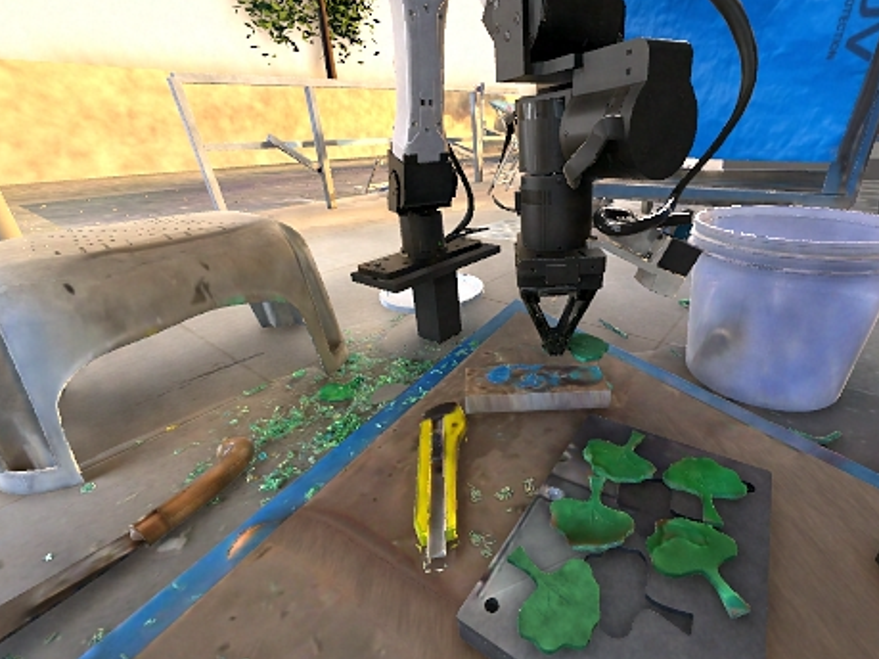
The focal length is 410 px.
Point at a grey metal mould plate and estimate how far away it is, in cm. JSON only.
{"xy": [671, 627], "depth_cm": 21.0}
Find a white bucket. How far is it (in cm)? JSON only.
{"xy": [765, 301], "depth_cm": 42.2}
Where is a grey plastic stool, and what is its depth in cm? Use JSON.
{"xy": [56, 311], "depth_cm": 35.8}
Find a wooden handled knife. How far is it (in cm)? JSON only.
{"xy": [33, 604], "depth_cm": 27.7}
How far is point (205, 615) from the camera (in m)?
0.241
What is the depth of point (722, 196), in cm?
99.1
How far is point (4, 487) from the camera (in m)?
0.394
